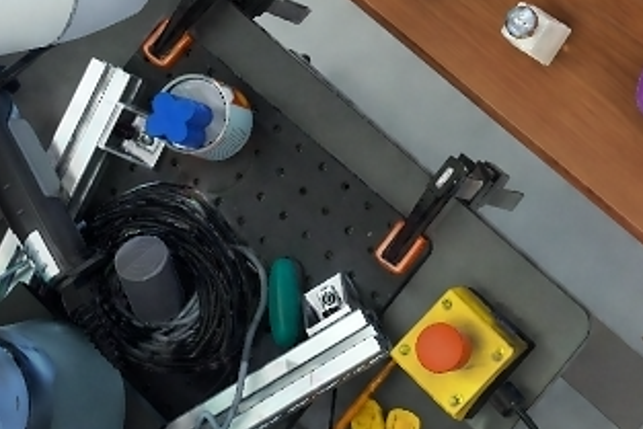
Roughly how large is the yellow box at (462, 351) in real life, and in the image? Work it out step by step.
Actual span ≈ 10.5 cm
Endpoints: (425, 316), (523, 408)
Span in pixels = √((523 - 425)² + (408 - 316)²) = 134 px
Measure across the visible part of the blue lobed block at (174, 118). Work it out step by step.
Actual span ≈ 4.5 cm
Endpoints: (154, 112), (205, 129)
Span in pixels = √((205 - 154)² + (129 - 112)²) = 54 px
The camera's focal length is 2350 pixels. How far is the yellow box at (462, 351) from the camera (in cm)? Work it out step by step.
Depth = focal length · actual span / span in pixels = 2350 · 10.5 / 134 = 184.1 cm
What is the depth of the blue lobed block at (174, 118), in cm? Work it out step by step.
Depth = focal length · actual span / span in pixels = 2350 · 4.5 / 54 = 195.8 cm
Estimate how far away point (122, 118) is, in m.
1.91
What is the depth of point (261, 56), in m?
1.94
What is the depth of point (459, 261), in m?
1.88
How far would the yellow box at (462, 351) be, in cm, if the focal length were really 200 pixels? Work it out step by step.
Depth = focal length · actual span / span in pixels = 200 · 10.5 / 134 = 15.7 cm
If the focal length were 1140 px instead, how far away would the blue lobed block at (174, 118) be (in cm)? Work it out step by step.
Depth = focal length · actual span / span in pixels = 1140 · 4.5 / 54 = 95.0 cm
